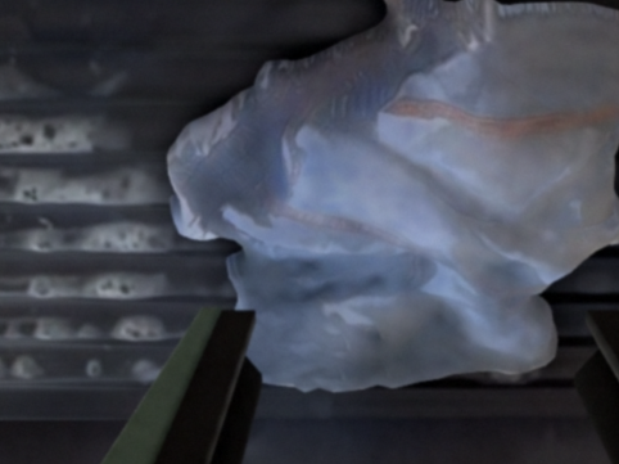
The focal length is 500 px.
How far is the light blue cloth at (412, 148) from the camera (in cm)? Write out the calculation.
True span ≈ 13.1 cm
Edge pixels: (361, 389), (444, 0)
Span in pixels = √((444 − 361)² + (389 − 0)²) = 398 px
Distance = focal length × true span / span in pixels = 500 × 13.1 / 398 = 16.5 cm
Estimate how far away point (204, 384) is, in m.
0.09
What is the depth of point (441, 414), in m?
0.21
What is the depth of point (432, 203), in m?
0.17
